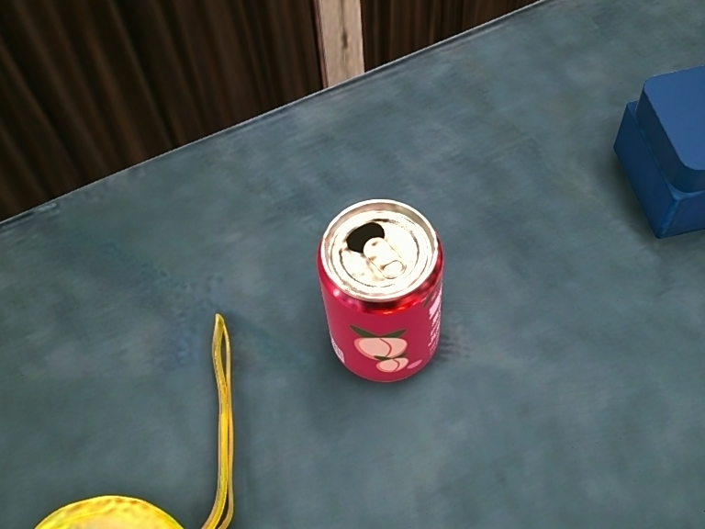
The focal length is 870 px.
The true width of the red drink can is 5.0 centimeters.
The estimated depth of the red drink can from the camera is 34.9 centimeters.
